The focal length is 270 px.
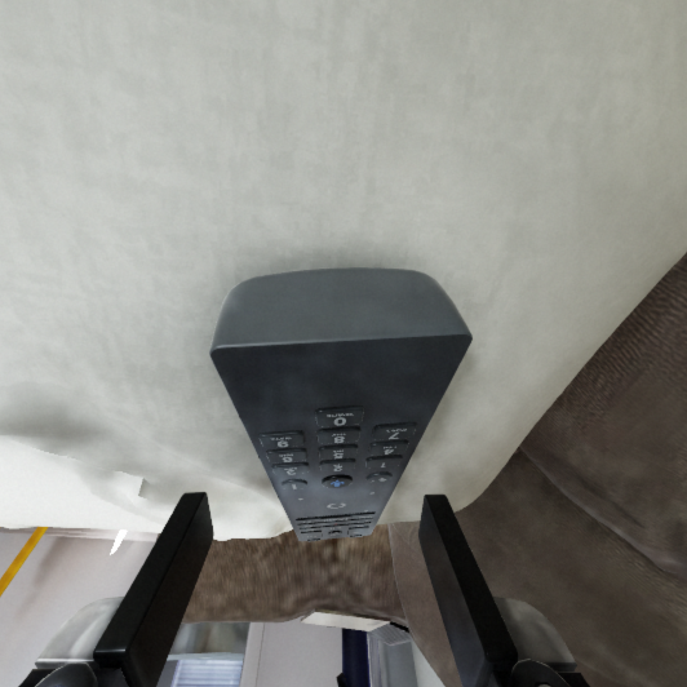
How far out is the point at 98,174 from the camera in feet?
0.144

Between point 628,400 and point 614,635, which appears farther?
point 614,635

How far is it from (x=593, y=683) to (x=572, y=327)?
0.503m

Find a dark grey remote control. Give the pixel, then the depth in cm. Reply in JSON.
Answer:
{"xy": [345, 336], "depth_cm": 4.3}

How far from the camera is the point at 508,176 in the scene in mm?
63

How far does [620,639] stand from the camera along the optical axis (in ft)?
1.015

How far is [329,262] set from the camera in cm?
6.3

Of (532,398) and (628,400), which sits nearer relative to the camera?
(532,398)

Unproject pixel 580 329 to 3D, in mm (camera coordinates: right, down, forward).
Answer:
(84, -6, 103)

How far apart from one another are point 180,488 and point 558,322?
6.41 inches

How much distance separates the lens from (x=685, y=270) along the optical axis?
0.155m

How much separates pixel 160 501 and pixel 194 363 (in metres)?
0.087

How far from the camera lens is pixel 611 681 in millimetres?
337

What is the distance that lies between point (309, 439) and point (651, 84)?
11.7cm

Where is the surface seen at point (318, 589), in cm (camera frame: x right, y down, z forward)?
(-6.5, 54.7, 65.4)

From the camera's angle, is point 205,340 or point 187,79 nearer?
point 187,79

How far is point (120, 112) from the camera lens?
0.041 m

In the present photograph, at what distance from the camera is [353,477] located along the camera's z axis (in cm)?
9.1
